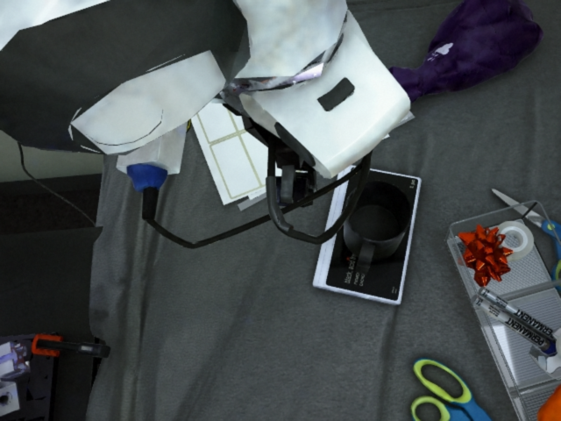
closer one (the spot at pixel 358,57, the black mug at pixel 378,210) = the spot at pixel 358,57
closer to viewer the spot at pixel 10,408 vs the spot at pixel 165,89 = the spot at pixel 165,89
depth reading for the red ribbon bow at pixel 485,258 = 0.65 m
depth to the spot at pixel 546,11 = 0.85 m
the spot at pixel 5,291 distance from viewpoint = 0.75 m
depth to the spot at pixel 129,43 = 0.18 m
